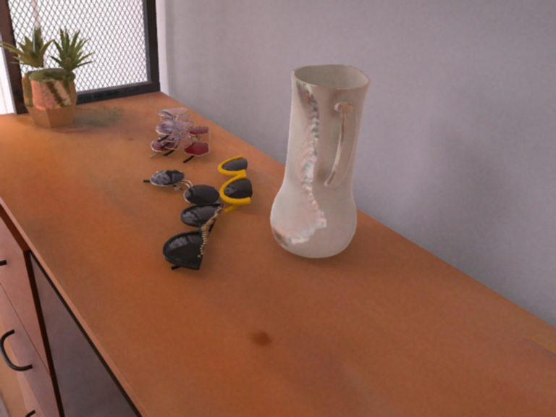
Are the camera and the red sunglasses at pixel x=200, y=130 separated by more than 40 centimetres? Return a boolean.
True
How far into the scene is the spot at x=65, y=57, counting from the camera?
87.6 centimetres
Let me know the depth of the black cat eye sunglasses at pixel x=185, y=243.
60.4 centimetres
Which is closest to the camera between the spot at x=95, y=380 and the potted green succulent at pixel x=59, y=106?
The spot at x=95, y=380
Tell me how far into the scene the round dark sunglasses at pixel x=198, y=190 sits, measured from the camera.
71.9 centimetres
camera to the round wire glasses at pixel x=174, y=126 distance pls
82.3 centimetres
